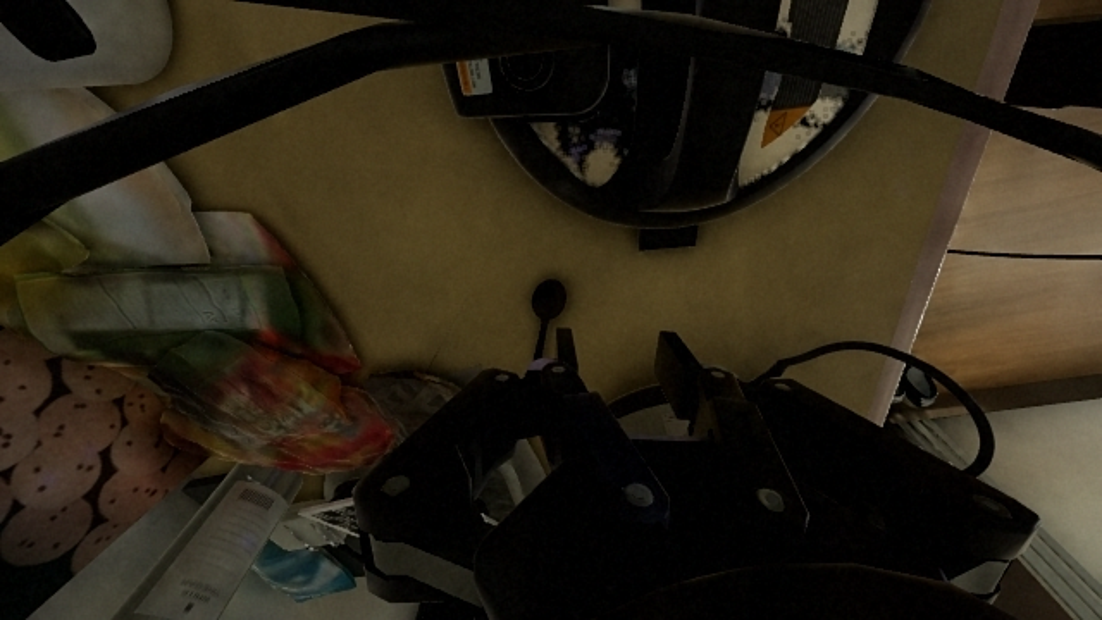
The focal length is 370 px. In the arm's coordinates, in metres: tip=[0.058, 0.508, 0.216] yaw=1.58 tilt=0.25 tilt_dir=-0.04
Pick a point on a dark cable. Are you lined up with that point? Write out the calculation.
Dark cable: pixel (978, 417)
Where the gripper would land: (591, 229)
Error right in the image: about 0.289 m
Error up in the image: about -0.096 m
Image right, in the arm's axes = (cos(yaw), sin(yaw)) = (cos(1.58), sin(1.58)) = (-0.009, 1.000)
Image up, in the arm's axes = (-sin(yaw), cos(yaw)) = (-1.000, -0.009)
Move = error right * image right + error up * image up = 0.289 * (-0.009, 1.000) + (-0.096) * (-1.000, -0.009) = (0.093, 0.290) m
New position = tip + move = (0.058, 0.508) + (0.093, 0.290) = (0.151, 0.798) m
Distance to move = sqrt(0.093^2 + 0.290^2) = 0.305 m
Lined up (within 0.02 m)? 0.305 >= 0.02, so no
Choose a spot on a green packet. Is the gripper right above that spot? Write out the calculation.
Green packet: pixel (119, 317)
Where the gripper would land: (591, 229)
Error right in the image: about -0.375 m
Error up in the image: about -0.075 m
Image right, in the arm's axes = (cos(yaw), sin(yaw)) = (cos(1.58), sin(1.58)) = (-0.009, 1.000)
Image up, in the arm's axes = (-sin(yaw), cos(yaw)) = (-1.000, -0.009)
Move = error right * image right + error up * image up = -0.375 * (-0.009, 1.000) + (-0.075) * (-1.000, -0.009) = (0.078, -0.374) m
New position = tip + move = (0.058, 0.508) + (0.078, -0.374) = (0.136, 0.134) m
Distance to move = sqrt(0.078^2 + (-0.374)^2) = 0.382 m
Lined up (within 0.02 m)? 0.382 >= 0.02, so no
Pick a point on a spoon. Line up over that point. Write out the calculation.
Spoon: pixel (548, 297)
Where the gripper would land: (591, 229)
Error right in the image: about -0.033 m
Error up in the image: about -0.066 m
Image right, in the arm's axes = (cos(yaw), sin(yaw)) = (cos(1.58), sin(1.58)) = (-0.009, 1.000)
Image up, in the arm's axes = (-sin(yaw), cos(yaw)) = (-1.000, -0.009)
Move = error right * image right + error up * image up = -0.033 * (-0.009, 1.000) + (-0.066) * (-1.000, -0.009) = (0.066, -0.032) m
New position = tip + move = (0.058, 0.508) + (0.066, -0.032) = (0.124, 0.476) m
Distance to move = sqrt(0.066^2 + (-0.032)^2) = 0.073 m
Already lined up (within 0.02 m)? 0.073 >= 0.02, so no
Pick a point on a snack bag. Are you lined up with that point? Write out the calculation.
Snack bag: pixel (257, 414)
Where the gripper would land: (591, 229)
Error right in the image: about -0.300 m
Error up in the image: about -0.174 m
Image right, in the arm's axes = (cos(yaw), sin(yaw)) = (cos(1.58), sin(1.58)) = (-0.009, 1.000)
Image up, in the arm's axes = (-sin(yaw), cos(yaw)) = (-1.000, -0.009)
Move = error right * image right + error up * image up = -0.300 * (-0.009, 1.000) + (-0.174) * (-1.000, -0.009) = (0.177, -0.298) m
New position = tip + move = (0.058, 0.508) + (0.177, -0.298) = (0.235, 0.210) m
Distance to move = sqrt(0.177^2 + (-0.298)^2) = 0.347 m
Lined up (within 0.02 m)? 0.347 >= 0.02, so no
